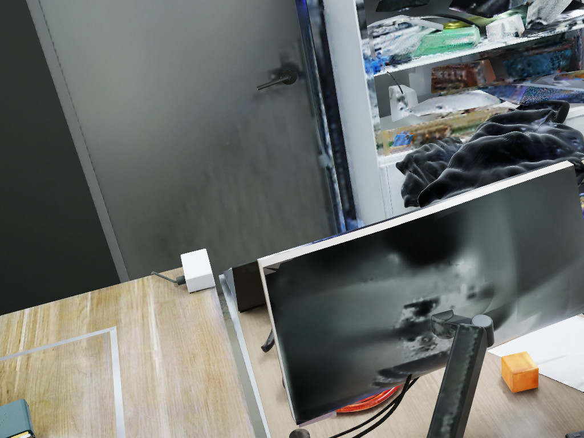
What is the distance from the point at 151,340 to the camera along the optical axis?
196.9cm

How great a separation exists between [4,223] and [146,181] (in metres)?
0.592

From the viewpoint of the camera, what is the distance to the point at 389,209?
3.177 m

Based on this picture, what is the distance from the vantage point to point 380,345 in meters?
1.387

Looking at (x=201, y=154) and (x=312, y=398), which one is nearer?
(x=312, y=398)

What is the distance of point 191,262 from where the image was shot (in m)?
2.173

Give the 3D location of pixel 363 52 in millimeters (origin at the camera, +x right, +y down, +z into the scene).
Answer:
(253, -588, 2868)

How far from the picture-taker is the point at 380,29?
9.427ft

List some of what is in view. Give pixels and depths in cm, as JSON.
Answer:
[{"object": "orange cube", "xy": [522, 370], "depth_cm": 162.0}]

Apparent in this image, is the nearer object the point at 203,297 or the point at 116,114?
the point at 203,297

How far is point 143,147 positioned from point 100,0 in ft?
1.988

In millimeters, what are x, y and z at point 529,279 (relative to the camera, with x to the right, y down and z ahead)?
(415, 105, 1416)

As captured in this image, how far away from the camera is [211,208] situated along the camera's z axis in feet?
11.426

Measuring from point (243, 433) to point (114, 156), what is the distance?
6.244 ft

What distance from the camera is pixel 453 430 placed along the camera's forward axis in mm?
1246

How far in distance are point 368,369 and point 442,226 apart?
0.290 meters

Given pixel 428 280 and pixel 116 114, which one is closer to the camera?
pixel 428 280

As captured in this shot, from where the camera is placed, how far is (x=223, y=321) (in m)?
1.983
